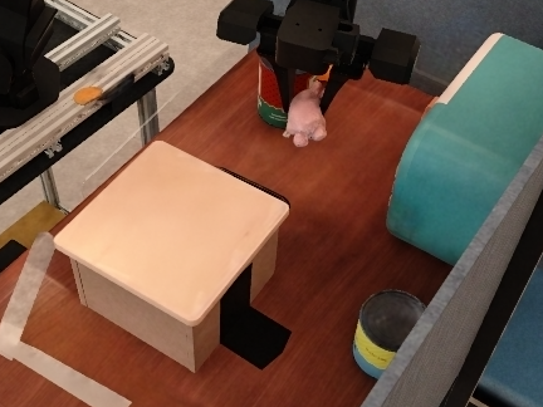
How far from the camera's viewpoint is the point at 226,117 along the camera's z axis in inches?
37.43

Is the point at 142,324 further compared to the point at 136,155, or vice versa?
the point at 136,155

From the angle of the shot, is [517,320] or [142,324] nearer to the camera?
[142,324]

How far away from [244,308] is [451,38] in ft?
1.479

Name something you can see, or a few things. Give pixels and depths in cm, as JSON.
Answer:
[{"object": "light wooden box", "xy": [133, 259], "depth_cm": 68.3}, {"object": "pink toy", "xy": [307, 113], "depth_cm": 77.2}]

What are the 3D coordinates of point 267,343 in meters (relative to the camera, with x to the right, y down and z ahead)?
(-0.004, 0.131, 0.753)

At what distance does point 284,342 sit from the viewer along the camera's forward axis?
29.71 inches

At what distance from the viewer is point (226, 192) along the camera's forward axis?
2.415 ft

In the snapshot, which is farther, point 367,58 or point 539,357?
point 539,357

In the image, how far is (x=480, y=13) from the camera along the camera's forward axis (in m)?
0.959

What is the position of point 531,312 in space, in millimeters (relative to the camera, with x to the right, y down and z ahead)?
(331, 139, 1026)

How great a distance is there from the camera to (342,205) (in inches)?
34.24

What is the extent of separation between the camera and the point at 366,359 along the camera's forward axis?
0.724 meters

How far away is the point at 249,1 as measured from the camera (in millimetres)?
769

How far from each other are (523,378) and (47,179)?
90.6cm

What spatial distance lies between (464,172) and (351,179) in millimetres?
195

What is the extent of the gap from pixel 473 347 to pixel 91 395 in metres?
0.385

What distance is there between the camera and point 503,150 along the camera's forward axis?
0.718 m
